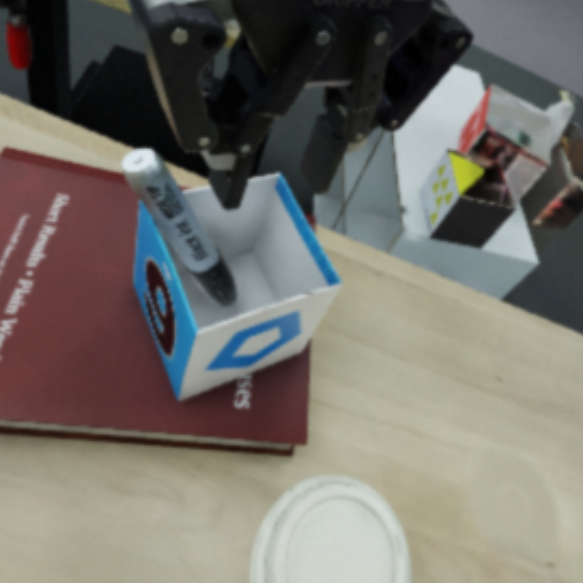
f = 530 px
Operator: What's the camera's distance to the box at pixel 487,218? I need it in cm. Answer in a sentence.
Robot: Its depth is about 86.4 centimetres.
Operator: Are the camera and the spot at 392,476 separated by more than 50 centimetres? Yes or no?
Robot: No.
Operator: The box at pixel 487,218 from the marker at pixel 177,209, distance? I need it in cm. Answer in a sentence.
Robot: It's about 70.1 centimetres.
